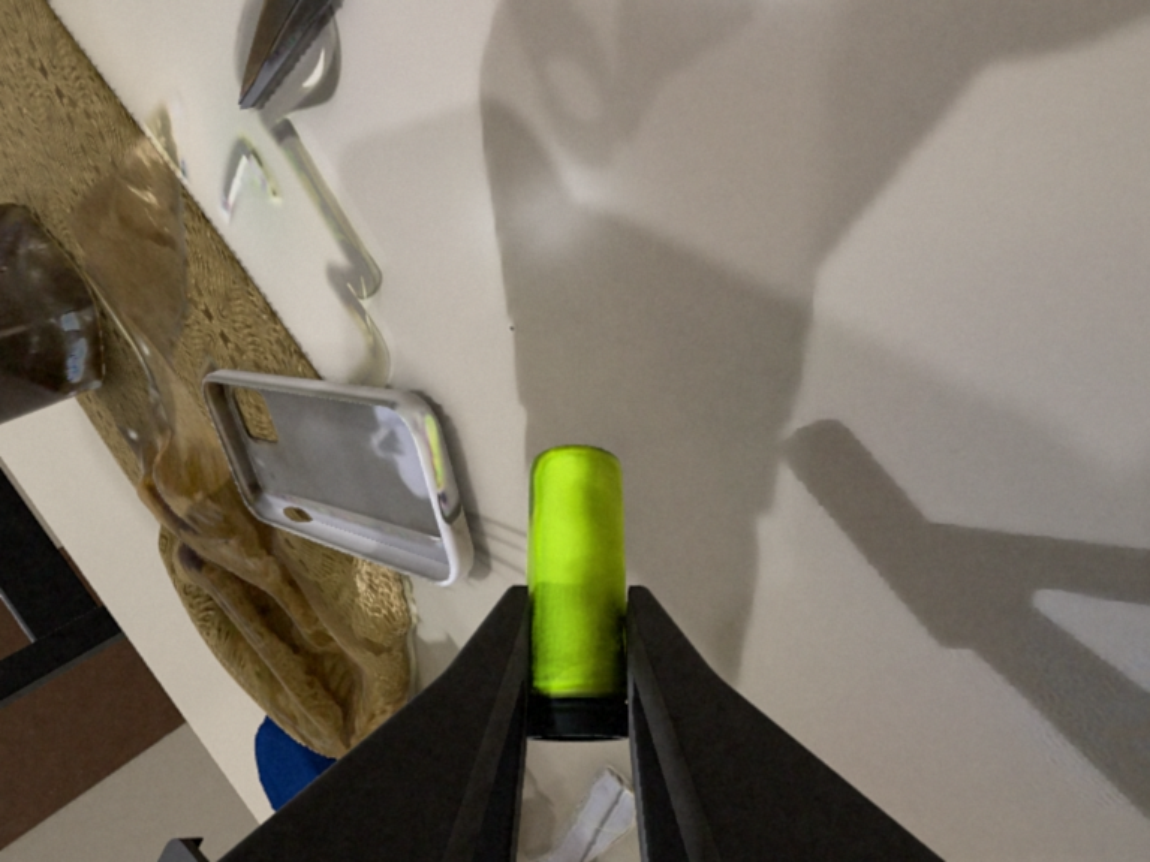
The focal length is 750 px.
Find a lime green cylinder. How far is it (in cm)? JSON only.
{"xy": [569, 527], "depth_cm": 12.6}
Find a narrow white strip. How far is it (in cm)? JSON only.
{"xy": [611, 795], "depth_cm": 27.2}
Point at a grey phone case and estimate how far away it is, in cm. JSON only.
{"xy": [402, 472], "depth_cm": 26.9}
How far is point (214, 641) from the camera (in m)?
0.426
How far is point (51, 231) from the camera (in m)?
0.392
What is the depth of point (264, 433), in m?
0.331
